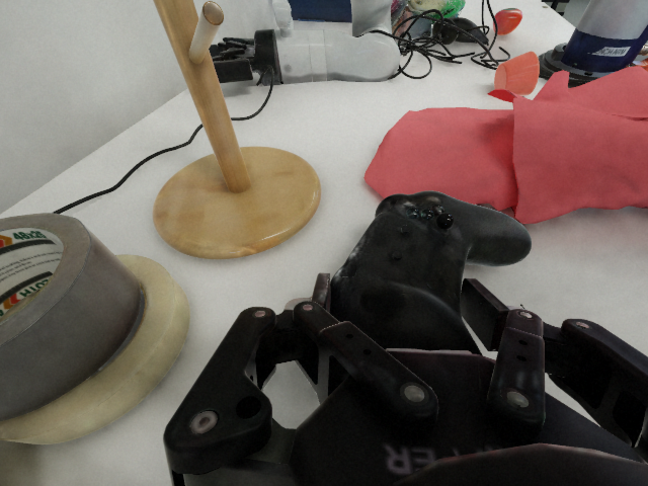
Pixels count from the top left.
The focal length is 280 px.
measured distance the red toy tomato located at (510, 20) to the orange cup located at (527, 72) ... 36.9 centimeters
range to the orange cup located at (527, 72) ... 38.2 centimeters
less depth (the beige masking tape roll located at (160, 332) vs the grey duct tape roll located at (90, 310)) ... The grey duct tape roll
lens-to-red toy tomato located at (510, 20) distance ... 60.7 centimeters
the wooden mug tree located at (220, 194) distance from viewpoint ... 27.8 centimeters
